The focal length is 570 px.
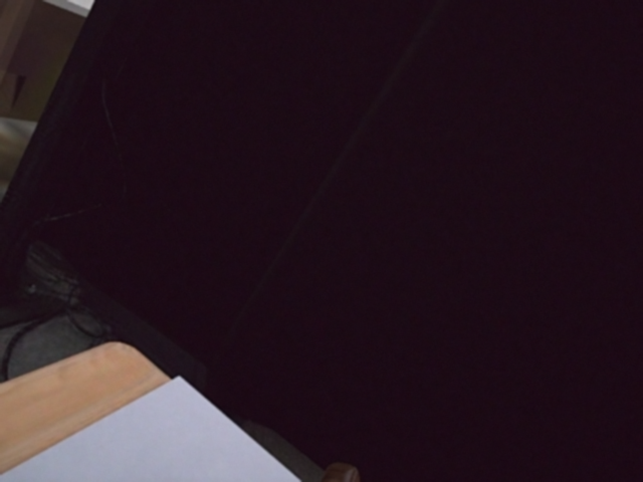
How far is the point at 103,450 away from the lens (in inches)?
17.83

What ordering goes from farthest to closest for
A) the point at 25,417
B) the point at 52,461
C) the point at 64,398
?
the point at 64,398
the point at 25,417
the point at 52,461

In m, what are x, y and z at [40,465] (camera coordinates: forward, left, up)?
(0.410, 0.204, -0.163)

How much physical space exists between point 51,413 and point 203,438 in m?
0.13

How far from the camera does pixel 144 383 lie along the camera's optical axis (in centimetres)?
57.8

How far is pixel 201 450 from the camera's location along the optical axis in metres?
0.51

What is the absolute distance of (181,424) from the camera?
20.77 inches

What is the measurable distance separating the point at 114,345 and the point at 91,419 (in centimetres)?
11.4

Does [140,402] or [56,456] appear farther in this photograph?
[140,402]

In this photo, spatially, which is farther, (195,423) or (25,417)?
(195,423)

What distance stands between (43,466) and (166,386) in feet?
0.53

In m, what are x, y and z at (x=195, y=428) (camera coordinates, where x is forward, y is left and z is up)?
(0.533, 0.119, -0.177)

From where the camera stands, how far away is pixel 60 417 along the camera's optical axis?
1.583 feet

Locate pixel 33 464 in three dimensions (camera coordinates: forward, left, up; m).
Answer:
(0.408, 0.208, -0.161)

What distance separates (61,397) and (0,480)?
12.2 centimetres

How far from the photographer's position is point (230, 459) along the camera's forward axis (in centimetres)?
52.3

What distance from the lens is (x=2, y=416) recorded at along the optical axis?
452 millimetres

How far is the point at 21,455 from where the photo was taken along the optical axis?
1.414 ft

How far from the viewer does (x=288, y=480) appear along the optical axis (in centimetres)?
54.2

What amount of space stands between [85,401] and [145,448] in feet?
0.26

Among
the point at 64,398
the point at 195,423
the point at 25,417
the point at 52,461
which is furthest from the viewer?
the point at 195,423

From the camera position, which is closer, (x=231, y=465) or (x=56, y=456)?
(x=56, y=456)

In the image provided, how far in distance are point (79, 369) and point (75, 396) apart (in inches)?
1.50
